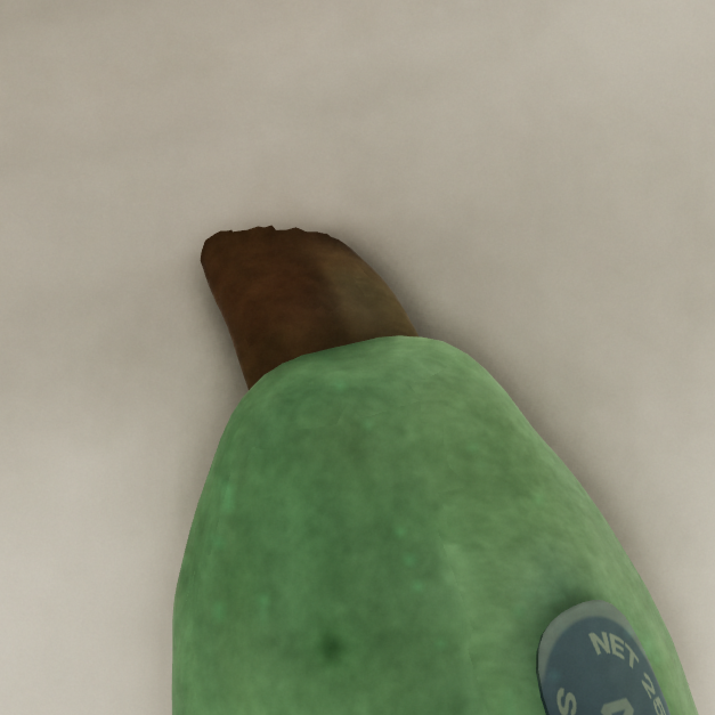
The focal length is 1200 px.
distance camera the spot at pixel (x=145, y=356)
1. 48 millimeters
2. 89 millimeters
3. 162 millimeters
3

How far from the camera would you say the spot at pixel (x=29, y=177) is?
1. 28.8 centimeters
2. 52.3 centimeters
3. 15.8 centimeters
3

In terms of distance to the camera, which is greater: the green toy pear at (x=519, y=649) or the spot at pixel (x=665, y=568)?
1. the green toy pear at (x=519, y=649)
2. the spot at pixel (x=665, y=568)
2

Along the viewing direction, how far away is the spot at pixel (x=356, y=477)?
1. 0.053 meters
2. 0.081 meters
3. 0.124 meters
3

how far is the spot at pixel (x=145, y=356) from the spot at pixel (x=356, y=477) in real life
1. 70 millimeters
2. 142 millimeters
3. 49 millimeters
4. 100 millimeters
3

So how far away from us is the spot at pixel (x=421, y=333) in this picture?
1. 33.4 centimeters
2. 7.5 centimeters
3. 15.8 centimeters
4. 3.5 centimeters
3

